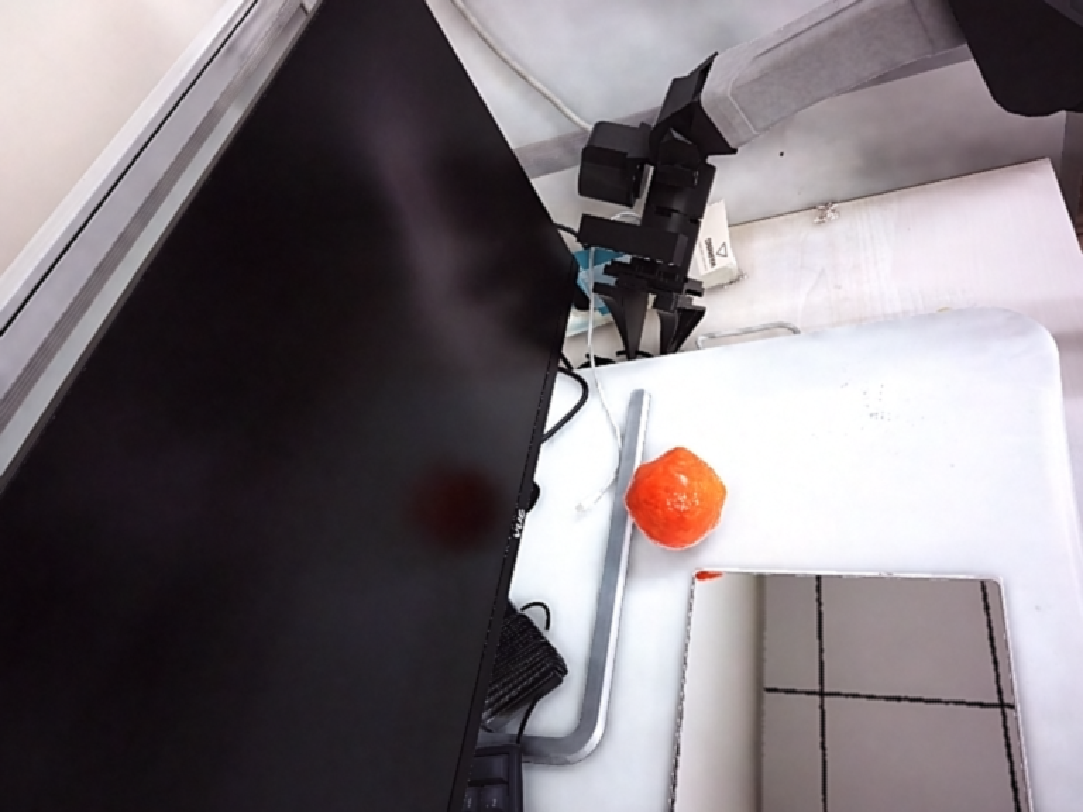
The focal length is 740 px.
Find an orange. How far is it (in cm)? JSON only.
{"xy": [683, 515], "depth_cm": 52.6}
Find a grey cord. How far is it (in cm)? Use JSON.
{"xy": [574, 119], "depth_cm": 75.1}
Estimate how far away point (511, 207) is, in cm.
58.9
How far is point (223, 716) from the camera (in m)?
0.313
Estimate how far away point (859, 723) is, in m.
0.452
